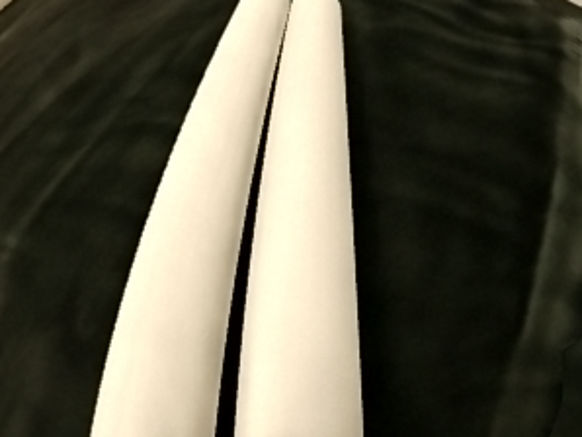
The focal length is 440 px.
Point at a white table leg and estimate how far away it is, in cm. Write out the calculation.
Pixel: (301, 229)
Opposite edges: (240, 373), (359, 370)
Span in pixels = √((359 − 240)² + (373 − 370)²) = 119 px
Actual span ≈ 3.1 cm
Depth = focal length × actual span / span in pixels = 440 × 3.1 / 119 = 11.5 cm
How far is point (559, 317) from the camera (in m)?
0.143
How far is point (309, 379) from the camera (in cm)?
10.1
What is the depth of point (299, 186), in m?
0.133
